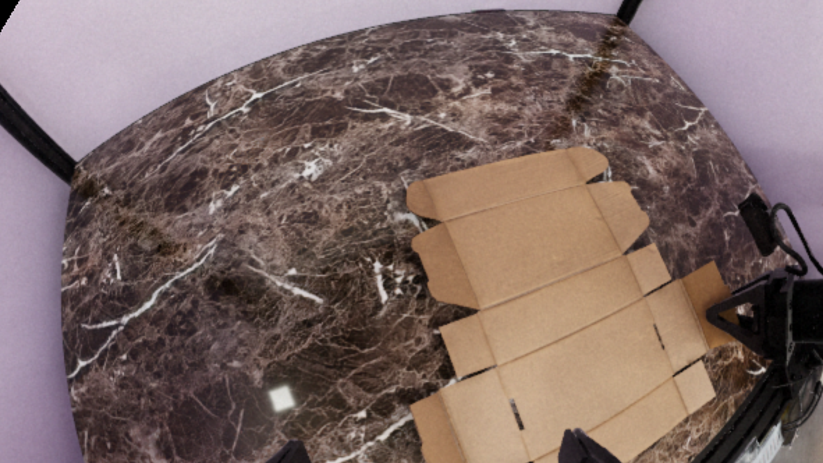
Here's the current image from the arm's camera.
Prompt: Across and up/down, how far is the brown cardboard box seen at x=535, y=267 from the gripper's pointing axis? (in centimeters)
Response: Right: 10.1cm; down: 3.3cm

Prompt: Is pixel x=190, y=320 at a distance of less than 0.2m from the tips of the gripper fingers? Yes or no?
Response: No

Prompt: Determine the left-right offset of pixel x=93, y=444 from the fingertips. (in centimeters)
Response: Left: 37.7cm

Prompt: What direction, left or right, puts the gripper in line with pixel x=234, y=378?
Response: Left

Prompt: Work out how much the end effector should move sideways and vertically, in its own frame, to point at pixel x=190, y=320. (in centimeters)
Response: Left: 23.0cm; down: 6.4cm

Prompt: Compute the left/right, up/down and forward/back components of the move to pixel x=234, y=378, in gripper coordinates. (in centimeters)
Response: Left: 17.2cm; down: 10.3cm; forward: 13.4cm

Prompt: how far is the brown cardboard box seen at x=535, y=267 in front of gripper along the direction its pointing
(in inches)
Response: 8.5in

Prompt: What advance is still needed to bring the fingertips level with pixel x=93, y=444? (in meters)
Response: 0.053m

